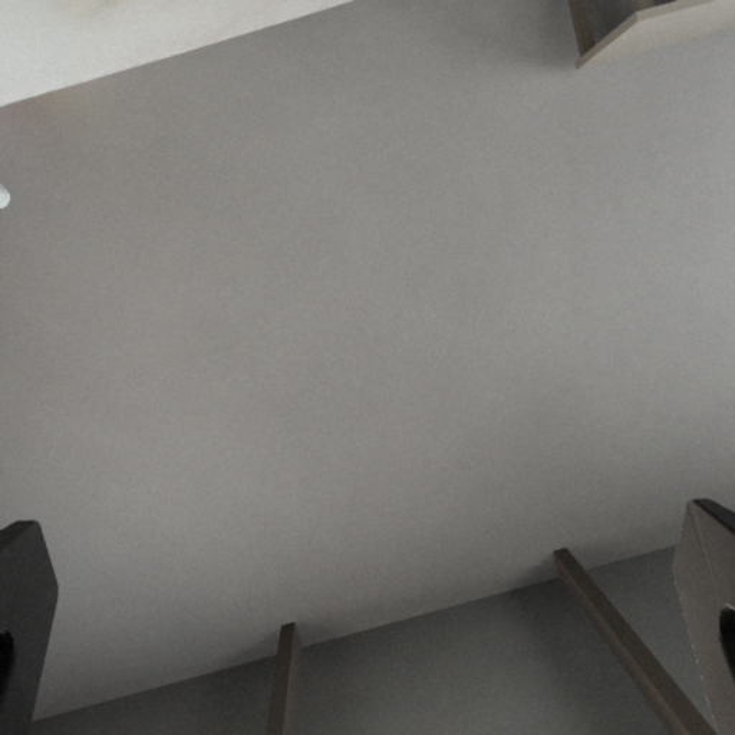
Give the depth of the spot at <29, 639> relative to the camera.

roughly 4.2 inches

Calculate the distance from the spot at <16, 722> to the spot at <679, 544>.

roughly 3.6 inches

The spot at <704, 679> is how far from the spot at <719, 632>?

roughly 0.4 inches

From where this photo was taken, how far away is the spot at <679, 544>?

roughly 4.5 inches

Work out how far the spot at <719, 632> is from the camera's viewpoint.

roughly 4.1 inches

What's the distance from my viewpoint to the spot at <16, 722>?

roughly 4.0 inches

